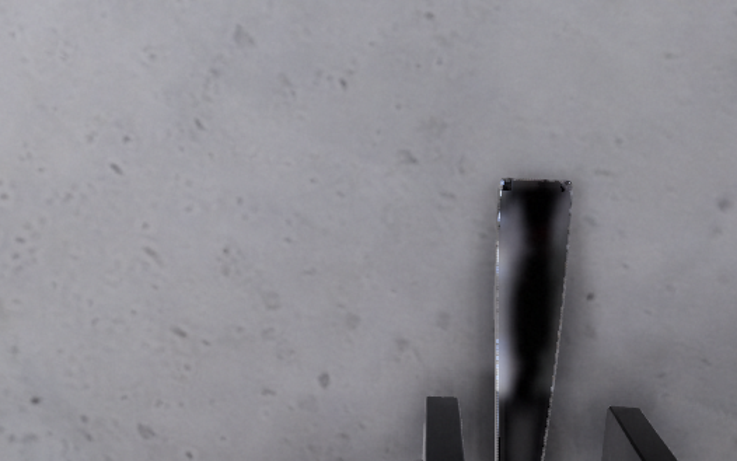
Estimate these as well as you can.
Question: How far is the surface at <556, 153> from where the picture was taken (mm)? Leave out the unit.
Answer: 159

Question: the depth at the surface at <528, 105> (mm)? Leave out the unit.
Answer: 158

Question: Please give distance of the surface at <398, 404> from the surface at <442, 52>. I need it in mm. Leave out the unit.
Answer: 80

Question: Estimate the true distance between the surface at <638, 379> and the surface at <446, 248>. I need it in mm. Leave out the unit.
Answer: 53

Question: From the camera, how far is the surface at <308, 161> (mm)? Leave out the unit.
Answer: 163

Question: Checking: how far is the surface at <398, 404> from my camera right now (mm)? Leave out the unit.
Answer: 171

